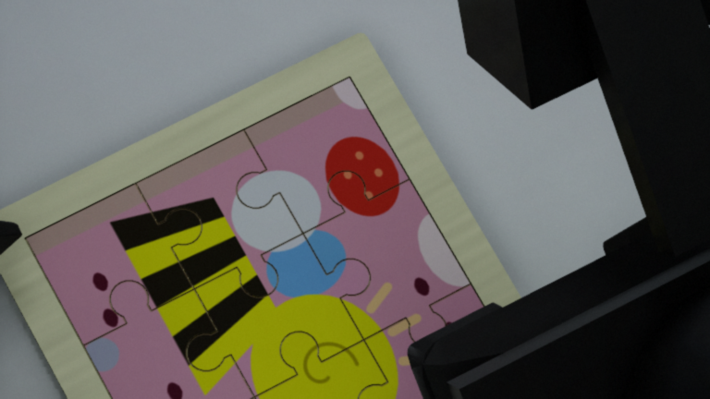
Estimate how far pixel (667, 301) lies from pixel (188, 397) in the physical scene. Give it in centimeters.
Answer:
~16 centimeters
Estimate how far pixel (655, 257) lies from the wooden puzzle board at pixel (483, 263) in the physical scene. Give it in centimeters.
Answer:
~12 centimeters
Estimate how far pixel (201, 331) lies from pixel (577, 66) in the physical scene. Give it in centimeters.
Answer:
~17 centimeters
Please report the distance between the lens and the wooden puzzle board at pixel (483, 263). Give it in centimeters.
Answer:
~52 centimeters
